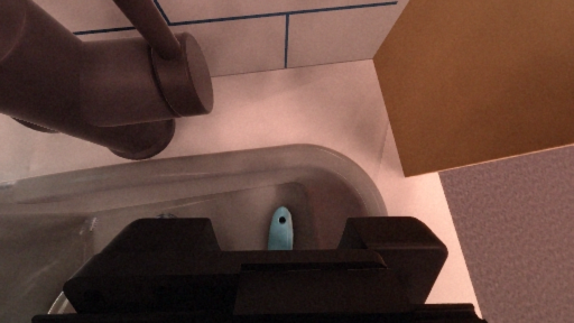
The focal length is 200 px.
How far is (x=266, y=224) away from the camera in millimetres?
164

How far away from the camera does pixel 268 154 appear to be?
0.10 meters

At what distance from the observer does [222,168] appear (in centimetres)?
10.2

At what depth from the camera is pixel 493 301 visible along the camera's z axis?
0.69 metres

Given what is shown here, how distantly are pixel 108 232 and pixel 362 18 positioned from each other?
0.23 metres

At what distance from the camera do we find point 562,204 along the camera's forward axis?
76.6cm

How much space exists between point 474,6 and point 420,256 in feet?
0.26

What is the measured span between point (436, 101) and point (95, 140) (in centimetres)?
14.1

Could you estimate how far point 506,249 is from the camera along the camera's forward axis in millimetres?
725

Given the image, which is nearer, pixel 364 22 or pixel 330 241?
pixel 364 22

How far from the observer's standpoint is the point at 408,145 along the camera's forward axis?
0.10 metres

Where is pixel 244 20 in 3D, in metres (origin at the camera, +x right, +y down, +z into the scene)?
(-0.018, -0.061, 0.087)

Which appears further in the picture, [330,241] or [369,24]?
[330,241]

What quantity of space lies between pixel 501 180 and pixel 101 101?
3.768ft

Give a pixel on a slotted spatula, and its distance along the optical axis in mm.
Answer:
(281,234), 151 mm

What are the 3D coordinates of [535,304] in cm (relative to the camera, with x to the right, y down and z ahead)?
(85.8, 49.4, 69.1)

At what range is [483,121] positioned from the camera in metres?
0.07

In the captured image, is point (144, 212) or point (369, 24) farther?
point (144, 212)
